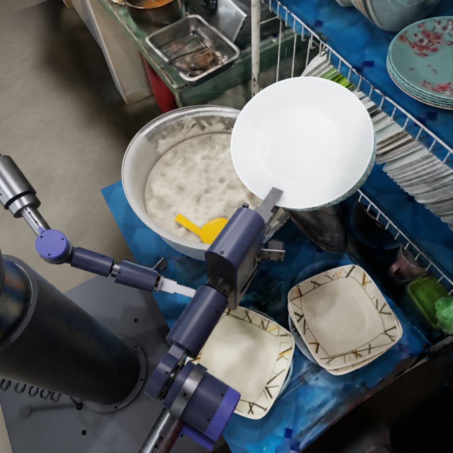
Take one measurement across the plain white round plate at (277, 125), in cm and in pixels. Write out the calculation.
True size ~ 22.7 cm
Edge pixels: (252, 192), (352, 92)
Size in pixels = sqrt((352 - 252)**2 + (192 - 92)**2) = 141 px
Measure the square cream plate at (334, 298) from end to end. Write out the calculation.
True size ~ 21.9 cm
Edge pixels: (321, 272), (364, 359)
Size in pixels = sqrt((364 - 321)**2 + (359 - 272)**2) = 97 px
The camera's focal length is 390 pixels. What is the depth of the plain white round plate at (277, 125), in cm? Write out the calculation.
Depth = focal length * true size / size in pixels = 390 * 22.7 / 141 = 62.8 cm
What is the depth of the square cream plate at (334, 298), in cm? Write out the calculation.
Depth = focal length * true size / size in pixels = 390 * 21.9 / 97 = 88.1 cm
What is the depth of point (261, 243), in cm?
55.7
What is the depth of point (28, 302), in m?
0.532
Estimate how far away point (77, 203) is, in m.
1.808
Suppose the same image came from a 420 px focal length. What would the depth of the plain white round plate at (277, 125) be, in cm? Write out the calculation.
Depth = focal length * true size / size in pixels = 420 * 22.7 / 141 = 67.6 cm
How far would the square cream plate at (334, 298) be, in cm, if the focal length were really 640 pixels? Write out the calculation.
Depth = focal length * true size / size in pixels = 640 * 21.9 / 97 = 144.5 cm
